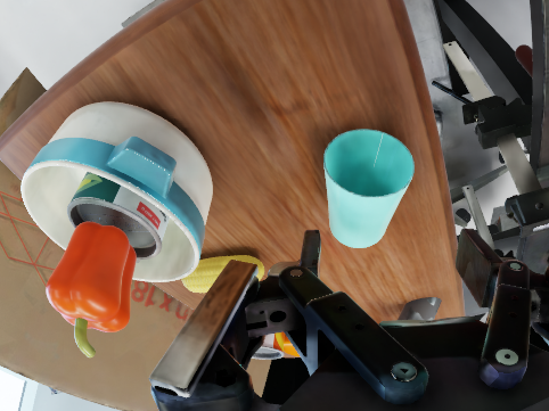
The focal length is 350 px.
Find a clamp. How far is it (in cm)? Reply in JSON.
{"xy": [496, 121], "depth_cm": 26.5}
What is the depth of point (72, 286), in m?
0.134
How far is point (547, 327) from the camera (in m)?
0.107
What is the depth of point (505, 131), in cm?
26.1
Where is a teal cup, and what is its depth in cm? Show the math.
Location: (354, 163)
Edges: (365, 128), (376, 242)
Apparent size = √((376 − 365)² + (242 − 128)²) = 115 px
Actual size ≈ 7.2 cm
Distance = focal length × actual size / apparent size = 350 × 7.2 / 115 = 21.9 cm
